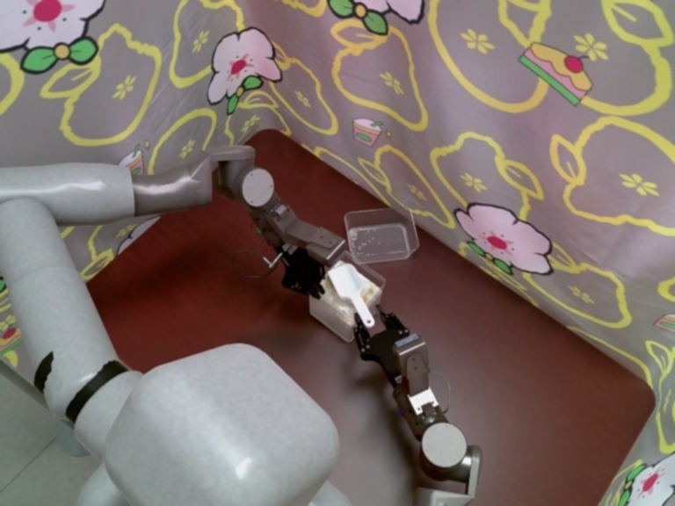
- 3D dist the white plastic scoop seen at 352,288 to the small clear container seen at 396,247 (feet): 0.7
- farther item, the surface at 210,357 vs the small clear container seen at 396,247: small clear container seen at 396,247
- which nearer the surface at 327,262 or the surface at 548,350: surface at 327,262
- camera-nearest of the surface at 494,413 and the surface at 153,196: surface at 153,196
